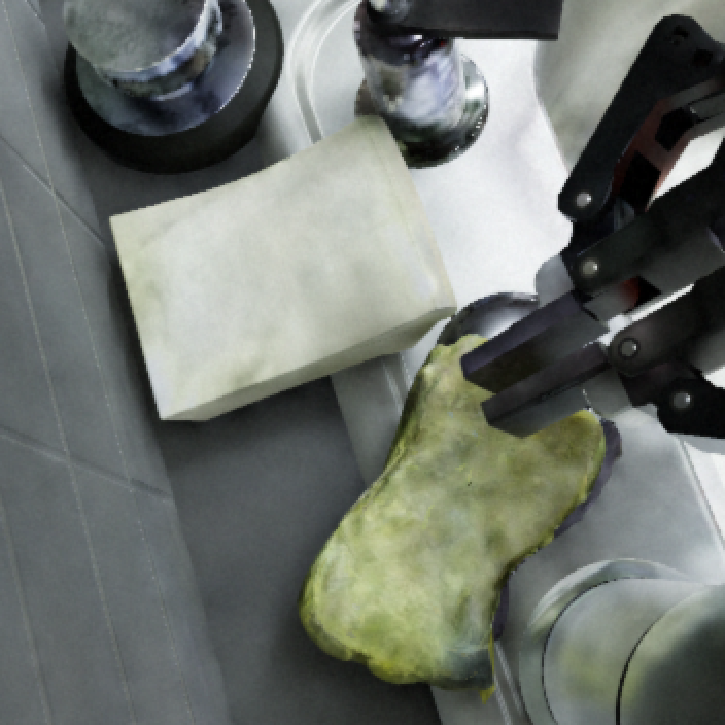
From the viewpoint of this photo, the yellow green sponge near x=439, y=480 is 0.324 metres away.
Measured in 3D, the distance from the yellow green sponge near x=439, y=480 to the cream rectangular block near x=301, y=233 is 0.089 metres.
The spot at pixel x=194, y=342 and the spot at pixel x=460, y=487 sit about 0.095 metres from each other.
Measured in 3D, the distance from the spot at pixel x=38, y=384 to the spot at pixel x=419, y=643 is 0.132 metres.
